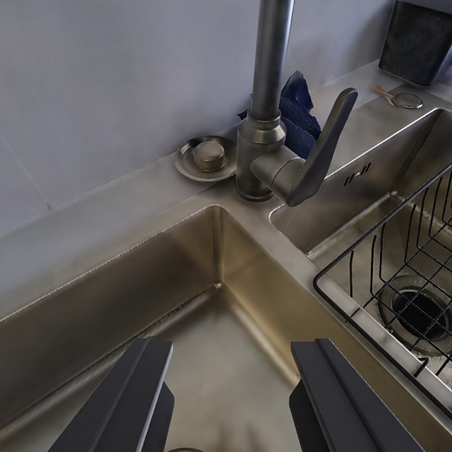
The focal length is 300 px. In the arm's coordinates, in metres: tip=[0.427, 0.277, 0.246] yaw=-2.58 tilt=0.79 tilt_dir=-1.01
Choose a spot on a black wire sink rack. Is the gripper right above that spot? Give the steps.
Black wire sink rack: at (413, 377)
Spot straight below the gripper: (227, 434)
Gap right in the picture ≈ 0.129 m
Gap up in the picture ≈ 0.024 m
Picture right, in the arm's axes = (cos(yaw), sin(yaw)) = (cos(-2.58), sin(-2.58)) = (-0.846, -0.533)
Picture up, in the arm's axes = (-sin(yaw), cos(yaw)) = (0.533, -0.846)
Move = gap right × picture right + gap up × picture up = 0.129 × (-0.846, -0.533) + 0.024 × (0.533, -0.846) = (-0.096, -0.089) m
Target = tip + move = (0.427, 0.277) + (-0.096, -0.089) = (0.331, 0.188) m
Length of the move = √((-0.096)² + (-0.089)²) = 0.131 m
Lined up (within 0.02 m)? 0.131 ≥ 0.02, so no
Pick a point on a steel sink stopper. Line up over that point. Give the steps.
Steel sink stopper: at (198, 151)
Spot straight below the gripper: (227, 434)
Gap right in the picture ≈ -0.032 m
Gap up in the picture ≈ 0.252 m
Picture right, in the arm's axes = (cos(yaw), sin(yaw)) = (cos(-2.58), sin(-2.58)) = (-0.846, -0.533)
Picture up, in the arm's axes = (-sin(yaw), cos(yaw)) = (0.533, -0.846)
Move = gap right × picture right + gap up × picture up = -0.032 × (-0.846, -0.533) + 0.252 × (0.533, -0.846) = (0.161, -0.196) m
Target = tip + move = (0.427, 0.277) + (0.161, -0.196) = (0.588, 0.081) m
Length of the move = √(0.161² + (-0.196)²) = 0.254 m
Lined up to begin with (within 0.02 m)? 0.254 ≥ 0.02, so no
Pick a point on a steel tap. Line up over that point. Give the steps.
Steel tap: at (264, 135)
Spot straight below the gripper: (227, 434)
Gap right in the picture ≈ 0.032 m
Gap up in the picture ≈ 0.199 m
Picture right, in the arm's axes = (cos(yaw), sin(yaw)) = (cos(-2.58), sin(-2.58)) = (-0.846, -0.533)
Picture up, in the arm's axes = (-sin(yaw), cos(yaw)) = (0.533, -0.846)
Move = gap right × picture right + gap up × picture up = 0.032 × (-0.846, -0.533) + 0.199 × (0.533, -0.846) = (0.079, -0.185) m
Target = tip + move = (0.427, 0.277) + (0.079, -0.185) = (0.506, 0.092) m
Length of the move = √(0.079² + (-0.185)²) = 0.201 m
Lined up to begin with (within 0.02 m)? 0.201 ≥ 0.02, so no
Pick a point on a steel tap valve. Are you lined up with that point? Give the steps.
Steel tap valve: at (275, 166)
Spot straight below the gripper: (227, 434)
Gap right in the picture ≈ 0.042 m
Gap up in the picture ≈ 0.179 m
Picture right, in the arm's axes = (cos(yaw), sin(yaw)) = (cos(-2.58), sin(-2.58)) = (-0.846, -0.533)
Picture up, in the arm's axes = (-sin(yaw), cos(yaw)) = (0.533, -0.846)
Move = gap right × picture right + gap up × picture up = 0.042 × (-0.846, -0.533) + 0.179 × (0.533, -0.846) = (0.060, -0.174) m
Target = tip + move = (0.427, 0.277) + (0.060, -0.174) = (0.487, 0.103) m
Length of the move = √(0.060² + (-0.174)²) = 0.184 m
Lined up (within 0.02 m)? 0.184 ≥ 0.02, so no
